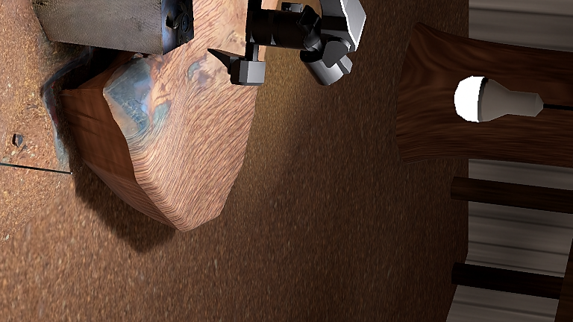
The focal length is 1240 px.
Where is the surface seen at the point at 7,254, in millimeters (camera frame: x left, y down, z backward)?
(461, 155, -2056)

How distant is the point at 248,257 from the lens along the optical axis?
127.22 inches

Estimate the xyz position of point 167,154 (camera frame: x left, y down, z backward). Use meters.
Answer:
(0.213, -0.011, -2.221)

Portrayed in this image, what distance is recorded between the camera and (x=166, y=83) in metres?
2.189

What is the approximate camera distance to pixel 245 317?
3.259m

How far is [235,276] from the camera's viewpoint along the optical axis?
3149mm

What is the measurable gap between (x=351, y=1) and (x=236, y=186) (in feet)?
4.229

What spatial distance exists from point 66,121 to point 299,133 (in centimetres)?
143.6

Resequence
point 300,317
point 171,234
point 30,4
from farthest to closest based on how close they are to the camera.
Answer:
point 300,317, point 171,234, point 30,4

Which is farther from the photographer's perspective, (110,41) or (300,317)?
(300,317)

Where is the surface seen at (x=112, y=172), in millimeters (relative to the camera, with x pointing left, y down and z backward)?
(304, 20, -2172)

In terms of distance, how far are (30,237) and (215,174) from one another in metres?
0.478

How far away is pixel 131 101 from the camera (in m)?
2.064

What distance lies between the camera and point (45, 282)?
85.64 inches

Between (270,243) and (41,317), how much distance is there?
4.173ft

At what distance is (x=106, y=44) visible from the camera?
6.661 ft

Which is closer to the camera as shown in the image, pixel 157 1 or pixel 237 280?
pixel 157 1

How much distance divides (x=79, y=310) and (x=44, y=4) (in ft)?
1.974

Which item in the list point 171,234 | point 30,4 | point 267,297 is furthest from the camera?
point 267,297

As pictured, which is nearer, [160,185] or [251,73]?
[251,73]

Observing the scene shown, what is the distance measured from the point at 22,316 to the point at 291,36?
0.687 m

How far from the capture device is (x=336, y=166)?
3958mm

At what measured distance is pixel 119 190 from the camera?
2.297m
